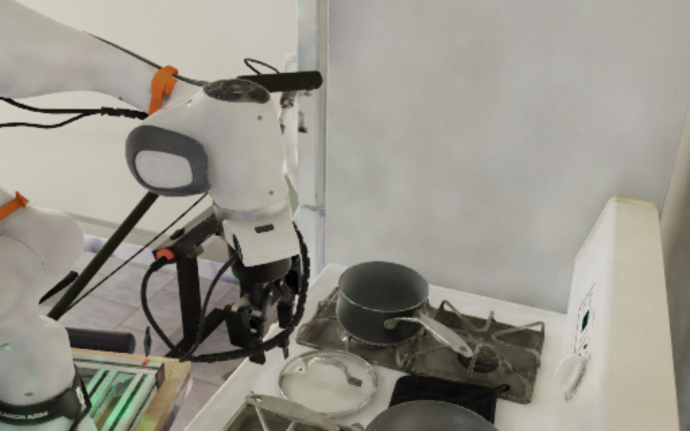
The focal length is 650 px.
The grey pot at 375,307 sits 50.0 inches from the camera.
Between the spot at 677,341 and the oven knob at 574,368, the one closer to the camera is the oven knob at 574,368.
From where the picture was taken, the spot at 119,348 is about 54.2 inches away.
The spot at 621,100 and the spot at 588,18 are 6.2 inches apart.
Checking the glass lid at 305,375 against the spot at 243,298, the farther from the camera turns out to be the glass lid at 305,375.
